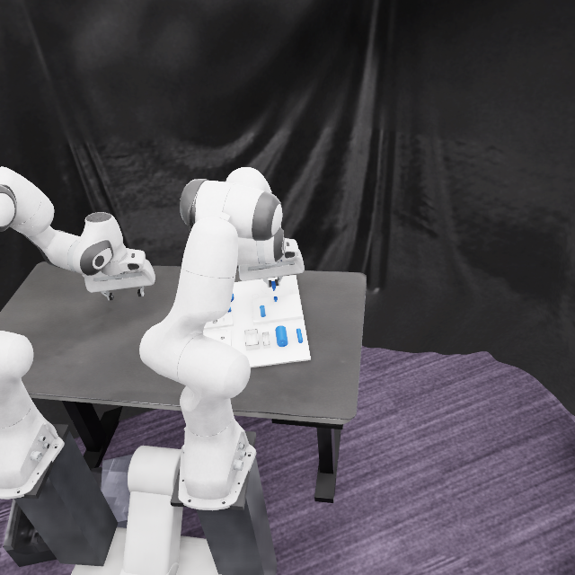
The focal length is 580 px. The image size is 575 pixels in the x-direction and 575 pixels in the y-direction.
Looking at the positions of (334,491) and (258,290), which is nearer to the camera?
(258,290)

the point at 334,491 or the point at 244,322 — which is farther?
the point at 334,491

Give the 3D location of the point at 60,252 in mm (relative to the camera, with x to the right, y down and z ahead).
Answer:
(-607, -93, 1562)

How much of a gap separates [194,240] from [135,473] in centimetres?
89.3

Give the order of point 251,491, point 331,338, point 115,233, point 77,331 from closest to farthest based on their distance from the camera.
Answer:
point 251,491 → point 115,233 → point 331,338 → point 77,331

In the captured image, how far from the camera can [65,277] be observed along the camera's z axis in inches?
80.95

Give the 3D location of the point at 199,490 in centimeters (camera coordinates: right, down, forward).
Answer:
(-20.0, 46.1, 132.1)

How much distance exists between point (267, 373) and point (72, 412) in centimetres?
95.3

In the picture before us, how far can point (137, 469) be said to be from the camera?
1709 millimetres

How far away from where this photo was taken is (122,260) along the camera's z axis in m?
1.66

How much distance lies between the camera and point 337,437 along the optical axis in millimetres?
2305

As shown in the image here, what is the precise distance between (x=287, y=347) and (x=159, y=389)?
382 millimetres

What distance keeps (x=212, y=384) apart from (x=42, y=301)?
3.493 ft

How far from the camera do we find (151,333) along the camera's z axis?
122.5cm

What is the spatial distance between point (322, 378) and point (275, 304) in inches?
12.79

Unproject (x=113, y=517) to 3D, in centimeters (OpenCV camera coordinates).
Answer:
(-55.2, 73.2, 185.5)

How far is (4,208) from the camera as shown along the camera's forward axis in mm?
1185

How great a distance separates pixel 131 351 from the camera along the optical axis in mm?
1747

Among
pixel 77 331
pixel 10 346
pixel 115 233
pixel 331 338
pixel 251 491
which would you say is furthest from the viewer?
pixel 77 331

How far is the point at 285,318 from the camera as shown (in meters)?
1.78

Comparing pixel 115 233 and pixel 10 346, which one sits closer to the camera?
pixel 10 346

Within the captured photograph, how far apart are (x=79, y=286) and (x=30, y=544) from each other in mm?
885

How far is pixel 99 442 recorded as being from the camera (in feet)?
7.66
